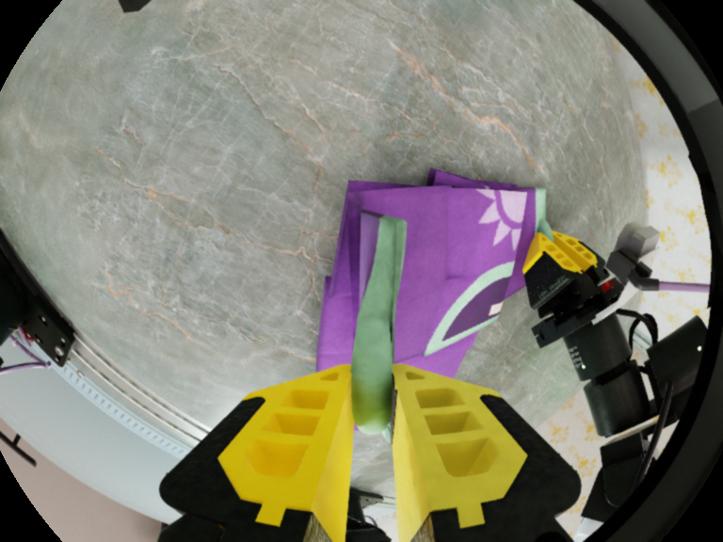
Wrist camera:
foreground pick, point (369, 323) vs point (249, 106): Point (369, 323)
measured depth of point (119, 151): 0.13 m
point (593, 309) observed depth: 0.17 m
closest to lens, point (198, 53) or point (615, 374): Point (198, 53)
point (179, 308) distance to camera: 0.20 m
